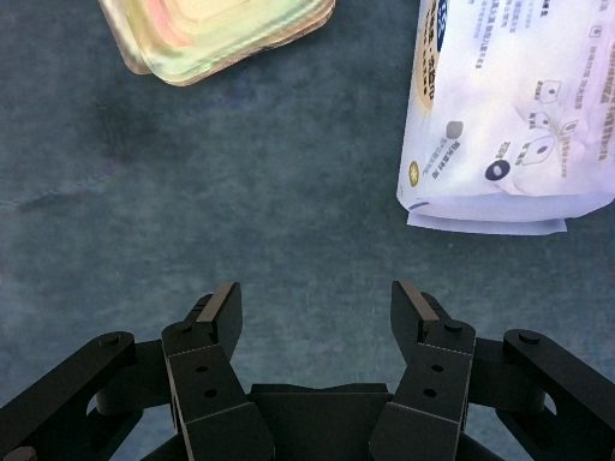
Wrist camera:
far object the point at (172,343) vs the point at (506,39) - The point at (506,39)
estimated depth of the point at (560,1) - 6.9 inches
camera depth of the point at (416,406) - 2.7 inches
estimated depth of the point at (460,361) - 3.3 inches
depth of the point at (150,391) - 4.1 inches
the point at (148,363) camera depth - 4.0 inches
